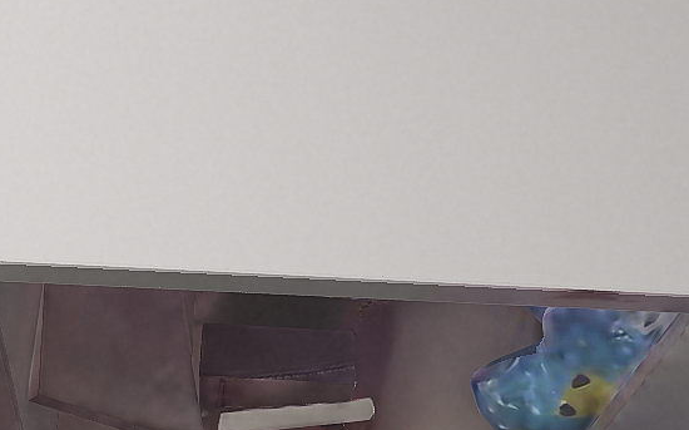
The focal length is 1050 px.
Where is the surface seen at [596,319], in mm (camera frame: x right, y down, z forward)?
(163, 67, 690)

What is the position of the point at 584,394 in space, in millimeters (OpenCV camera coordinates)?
(160, 119, 712)

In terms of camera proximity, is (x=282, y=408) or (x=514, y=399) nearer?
(x=282, y=408)

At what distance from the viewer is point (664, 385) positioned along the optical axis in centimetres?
64.8

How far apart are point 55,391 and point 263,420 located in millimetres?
134

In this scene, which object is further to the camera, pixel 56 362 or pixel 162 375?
pixel 162 375

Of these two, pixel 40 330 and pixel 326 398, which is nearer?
pixel 40 330

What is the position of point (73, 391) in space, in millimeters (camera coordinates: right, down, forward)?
(-167, 109, 647)

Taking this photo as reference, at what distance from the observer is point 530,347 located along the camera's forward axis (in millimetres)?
743

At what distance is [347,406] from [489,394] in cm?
11.8

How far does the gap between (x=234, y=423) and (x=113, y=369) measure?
0.281 ft

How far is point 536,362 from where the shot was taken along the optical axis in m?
0.72

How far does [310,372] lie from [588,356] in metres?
0.18

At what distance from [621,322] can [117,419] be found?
32.5 centimetres

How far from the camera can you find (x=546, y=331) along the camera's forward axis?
72.6 cm

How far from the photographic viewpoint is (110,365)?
679mm

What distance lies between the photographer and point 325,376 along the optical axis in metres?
0.71

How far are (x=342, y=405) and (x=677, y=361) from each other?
0.673ft

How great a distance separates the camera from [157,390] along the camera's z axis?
698mm

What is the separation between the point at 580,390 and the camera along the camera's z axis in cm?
71.2

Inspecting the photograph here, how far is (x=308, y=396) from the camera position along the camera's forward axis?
0.72 m
